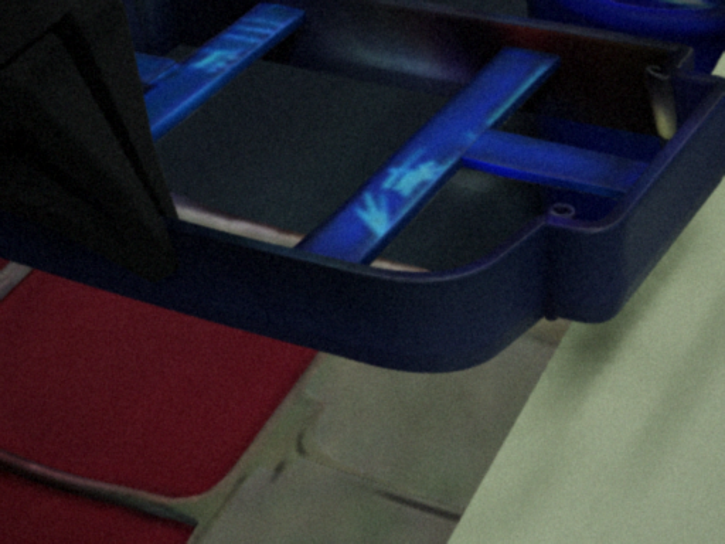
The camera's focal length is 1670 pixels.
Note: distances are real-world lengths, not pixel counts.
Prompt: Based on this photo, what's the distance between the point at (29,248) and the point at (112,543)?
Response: 45.3 cm

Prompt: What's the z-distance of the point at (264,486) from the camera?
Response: 95.1 cm

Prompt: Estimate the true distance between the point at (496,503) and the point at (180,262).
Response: 11.2 cm

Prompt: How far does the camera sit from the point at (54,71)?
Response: 44.1 cm

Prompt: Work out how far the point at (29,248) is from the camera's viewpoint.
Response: 51.3 cm

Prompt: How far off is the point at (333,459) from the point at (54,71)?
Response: 55.2 cm

